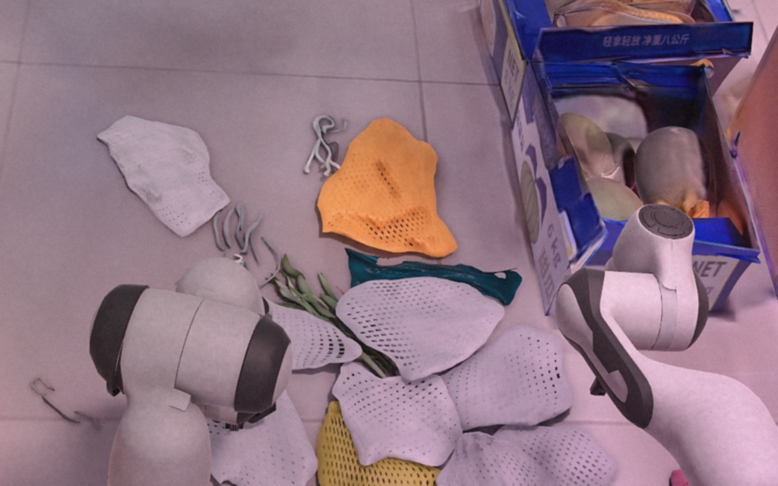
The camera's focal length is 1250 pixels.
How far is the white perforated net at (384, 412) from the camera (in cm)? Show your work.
Real span ≈ 19.0 cm
Edges: (342, 412), (458, 414)
Span in pixels = √((458 − 342)² + (414 − 412)²) = 116 px
Depth = focal length × real span / span in pixels = 1250 × 19.0 / 116 = 204.7 cm
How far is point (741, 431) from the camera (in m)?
1.27
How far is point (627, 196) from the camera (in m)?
2.20
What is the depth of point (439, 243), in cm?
226.0
